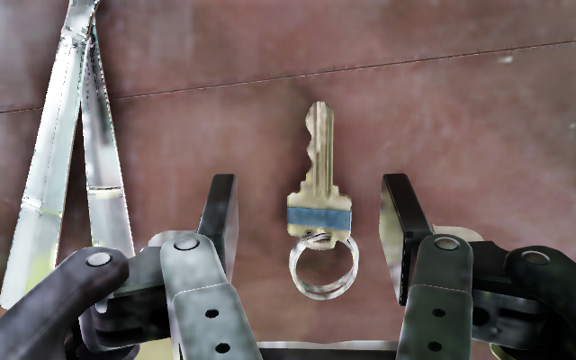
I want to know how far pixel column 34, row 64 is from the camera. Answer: Depth: 178 millimeters.
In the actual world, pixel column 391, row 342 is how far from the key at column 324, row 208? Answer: My estimate is 86 millimeters.
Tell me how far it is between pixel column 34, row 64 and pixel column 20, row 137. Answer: approx 25 millimeters
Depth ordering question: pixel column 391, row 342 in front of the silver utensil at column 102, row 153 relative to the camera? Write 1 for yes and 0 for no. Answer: 1
